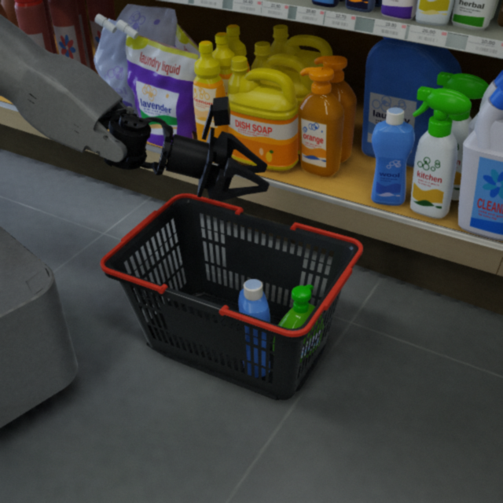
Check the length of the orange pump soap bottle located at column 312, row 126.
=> Roughly 16.2 centimeters at its longest.
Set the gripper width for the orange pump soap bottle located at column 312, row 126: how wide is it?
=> It's about 8.3 centimeters across.
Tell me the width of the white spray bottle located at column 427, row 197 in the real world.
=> Just about 7.1 centimeters.
